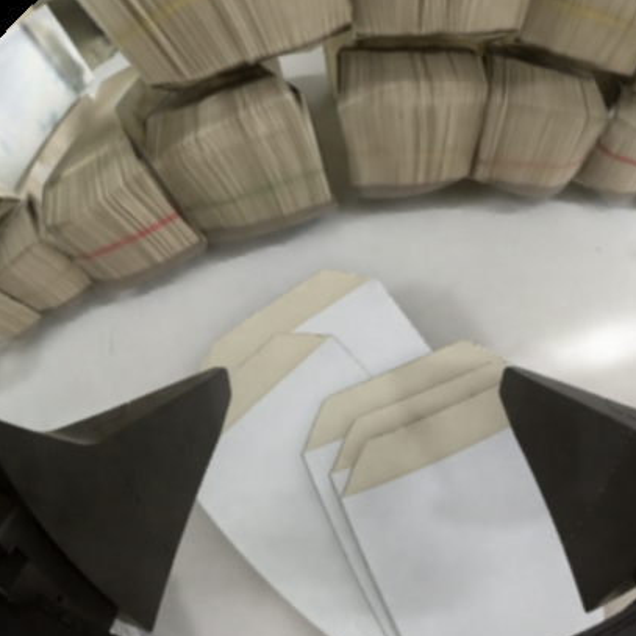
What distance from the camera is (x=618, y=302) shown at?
0.154 meters

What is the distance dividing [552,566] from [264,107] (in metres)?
0.250

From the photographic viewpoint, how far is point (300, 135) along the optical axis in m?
0.145

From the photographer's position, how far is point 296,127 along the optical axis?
5.53 inches

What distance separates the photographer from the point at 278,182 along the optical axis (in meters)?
0.165

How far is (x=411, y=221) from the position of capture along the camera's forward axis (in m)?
0.199

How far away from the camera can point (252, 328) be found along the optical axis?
15.2 centimetres

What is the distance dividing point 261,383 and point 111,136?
6.24 inches

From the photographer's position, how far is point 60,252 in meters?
0.163

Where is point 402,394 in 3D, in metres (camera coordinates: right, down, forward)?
(0.035, 0.032, 0.127)

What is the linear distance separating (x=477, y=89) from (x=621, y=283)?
0.569 ft

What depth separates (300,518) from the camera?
0.387 ft

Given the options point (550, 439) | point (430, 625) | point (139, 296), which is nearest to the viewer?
point (550, 439)

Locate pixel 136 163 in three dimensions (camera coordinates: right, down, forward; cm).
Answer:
(-9.3, -7.9, 13.1)

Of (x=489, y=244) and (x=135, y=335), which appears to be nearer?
(x=489, y=244)

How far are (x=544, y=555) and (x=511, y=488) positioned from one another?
0.042 meters

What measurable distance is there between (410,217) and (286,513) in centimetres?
18.8

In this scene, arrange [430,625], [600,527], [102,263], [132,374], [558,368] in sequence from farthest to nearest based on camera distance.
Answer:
[132,374] > [102,263] > [558,368] > [430,625] > [600,527]

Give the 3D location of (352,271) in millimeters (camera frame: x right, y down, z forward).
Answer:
(21, -29, 194)

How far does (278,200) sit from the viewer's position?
0.175 metres

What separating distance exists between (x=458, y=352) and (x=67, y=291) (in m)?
0.269

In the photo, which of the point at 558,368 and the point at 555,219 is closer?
the point at 558,368
